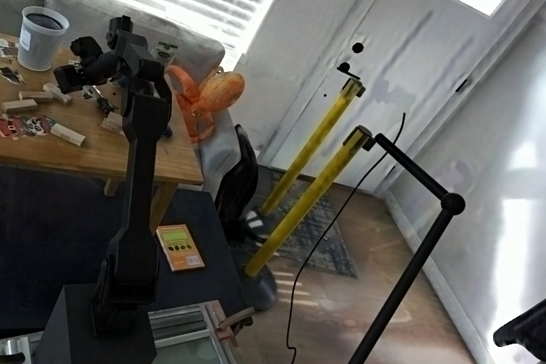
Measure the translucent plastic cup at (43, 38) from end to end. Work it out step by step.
Real size ≈ 16.9 cm
Edge pixels: (39, 70), (47, 8)
Size in pixels = √((47 − 39)² + (70 − 8)²) = 63 px
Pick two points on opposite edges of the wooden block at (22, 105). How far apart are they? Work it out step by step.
Real size ≈ 7.8 cm
Edge pixels: (2, 108), (37, 103)
Size in pixels = √((37 − 2)² + (108 − 103)²) = 35 px
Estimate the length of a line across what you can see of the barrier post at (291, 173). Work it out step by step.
Real size ≈ 100.5 cm
Edge pixels: (248, 234), (358, 80)
Size in pixels = √((358 − 248)² + (234 − 80)²) = 189 px
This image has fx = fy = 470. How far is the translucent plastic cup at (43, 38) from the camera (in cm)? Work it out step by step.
Depth = focal length × real size / size in pixels = 470 × 16.9 / 63 = 126.1 cm
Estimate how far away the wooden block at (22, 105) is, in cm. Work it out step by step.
Depth = focal length × real size / size in pixels = 470 × 7.8 / 35 = 104.7 cm
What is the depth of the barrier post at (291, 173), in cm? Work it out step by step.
Depth = focal length × real size / size in pixels = 470 × 100.5 / 189 = 249.9 cm
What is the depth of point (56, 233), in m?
1.530
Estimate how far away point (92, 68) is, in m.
1.092
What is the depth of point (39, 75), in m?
1.251
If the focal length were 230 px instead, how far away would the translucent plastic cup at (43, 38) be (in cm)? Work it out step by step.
Depth = focal length × real size / size in pixels = 230 × 16.9 / 63 = 61.7 cm
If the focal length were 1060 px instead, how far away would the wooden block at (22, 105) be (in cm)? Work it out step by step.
Depth = focal length × real size / size in pixels = 1060 × 7.8 / 35 = 236.2 cm
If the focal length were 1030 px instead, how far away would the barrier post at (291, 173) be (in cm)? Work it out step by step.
Depth = focal length × real size / size in pixels = 1030 × 100.5 / 189 = 547.7 cm
